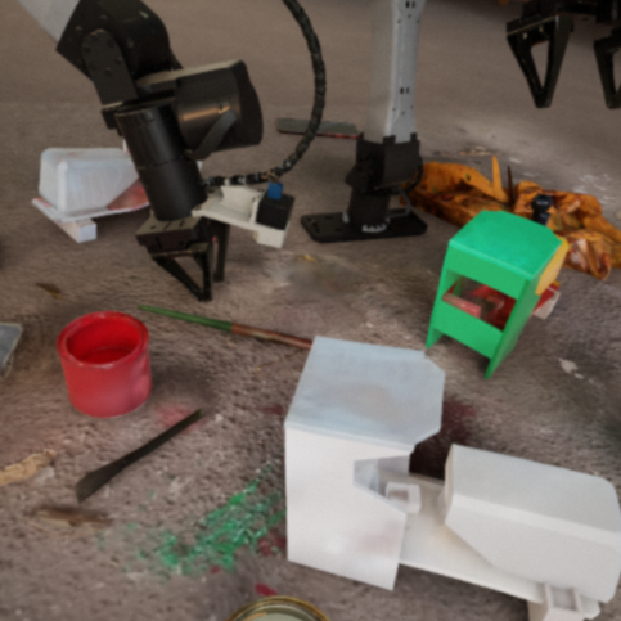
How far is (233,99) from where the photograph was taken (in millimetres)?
478

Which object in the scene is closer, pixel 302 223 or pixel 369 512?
pixel 369 512

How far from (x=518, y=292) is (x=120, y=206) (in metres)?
0.559

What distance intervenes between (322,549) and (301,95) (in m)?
1.275

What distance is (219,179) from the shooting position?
1.793ft

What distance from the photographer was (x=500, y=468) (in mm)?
406

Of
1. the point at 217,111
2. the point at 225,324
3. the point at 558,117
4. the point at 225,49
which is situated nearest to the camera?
the point at 217,111

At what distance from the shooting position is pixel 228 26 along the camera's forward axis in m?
2.058

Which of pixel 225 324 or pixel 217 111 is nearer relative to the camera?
pixel 217 111

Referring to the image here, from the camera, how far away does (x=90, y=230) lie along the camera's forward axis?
0.774m

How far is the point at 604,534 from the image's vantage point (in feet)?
1.218

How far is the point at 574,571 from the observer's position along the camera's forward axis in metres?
0.395

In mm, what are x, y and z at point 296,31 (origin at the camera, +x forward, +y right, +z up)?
(2139, -53, 1053)

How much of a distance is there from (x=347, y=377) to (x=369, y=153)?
502 millimetres

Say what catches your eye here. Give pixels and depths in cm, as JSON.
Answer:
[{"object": "dry leaf", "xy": [45, 458], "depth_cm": 49.0}, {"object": "paint brush", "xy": [225, 325], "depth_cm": 65.0}, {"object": "dark metal chisel", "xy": [93, 485], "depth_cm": 47.2}, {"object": "white toy model", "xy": [508, 523], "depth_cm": 38.3}, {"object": "open red paint can", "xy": [122, 360], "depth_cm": 50.5}]

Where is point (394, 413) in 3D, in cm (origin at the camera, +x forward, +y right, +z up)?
(35.6, 5.2, -6.4)

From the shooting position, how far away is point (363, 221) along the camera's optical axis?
86.9 centimetres

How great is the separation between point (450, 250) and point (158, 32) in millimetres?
343
